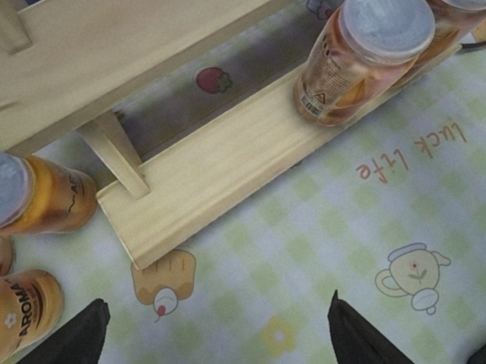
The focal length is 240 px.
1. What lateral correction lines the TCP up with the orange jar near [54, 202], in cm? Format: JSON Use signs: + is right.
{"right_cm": -13.1}
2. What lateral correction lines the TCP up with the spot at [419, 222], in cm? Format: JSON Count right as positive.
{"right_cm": 20.6}
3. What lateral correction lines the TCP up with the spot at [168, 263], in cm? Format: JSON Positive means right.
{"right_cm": -5.6}
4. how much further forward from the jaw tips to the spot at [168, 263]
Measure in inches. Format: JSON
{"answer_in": 4.7}
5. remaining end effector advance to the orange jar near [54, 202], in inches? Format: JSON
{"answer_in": 3.7}
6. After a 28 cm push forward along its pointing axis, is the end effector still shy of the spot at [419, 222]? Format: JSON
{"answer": false}
